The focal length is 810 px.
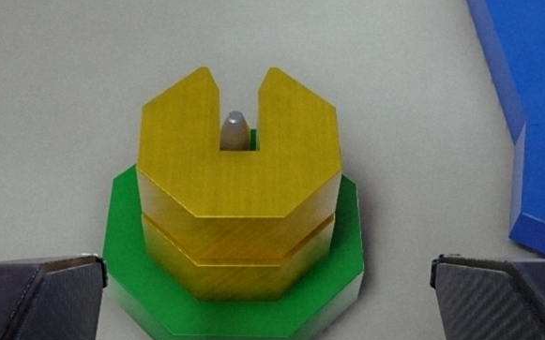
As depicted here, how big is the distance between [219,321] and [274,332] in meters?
0.010

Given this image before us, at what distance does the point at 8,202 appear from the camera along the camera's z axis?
0.181 metres

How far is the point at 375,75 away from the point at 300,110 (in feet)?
0.220

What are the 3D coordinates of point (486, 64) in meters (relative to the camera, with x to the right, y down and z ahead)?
(0.056, -0.028, 0.217)

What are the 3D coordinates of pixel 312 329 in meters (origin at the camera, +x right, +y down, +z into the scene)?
(0.008, 0.031, 0.158)

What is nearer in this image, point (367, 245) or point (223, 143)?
point (223, 143)

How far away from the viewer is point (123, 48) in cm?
21.5

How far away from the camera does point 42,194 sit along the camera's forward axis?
18.3 centimetres

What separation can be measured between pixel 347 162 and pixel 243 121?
0.058m

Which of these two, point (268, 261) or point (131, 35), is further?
point (131, 35)

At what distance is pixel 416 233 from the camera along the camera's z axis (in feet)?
0.594

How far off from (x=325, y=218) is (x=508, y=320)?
0.071 m

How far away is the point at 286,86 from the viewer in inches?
6.06

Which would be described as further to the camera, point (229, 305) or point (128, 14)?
point (128, 14)

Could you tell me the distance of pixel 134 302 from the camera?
0.155m

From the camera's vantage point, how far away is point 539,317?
7.5 cm

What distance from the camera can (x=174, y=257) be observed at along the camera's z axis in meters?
0.149
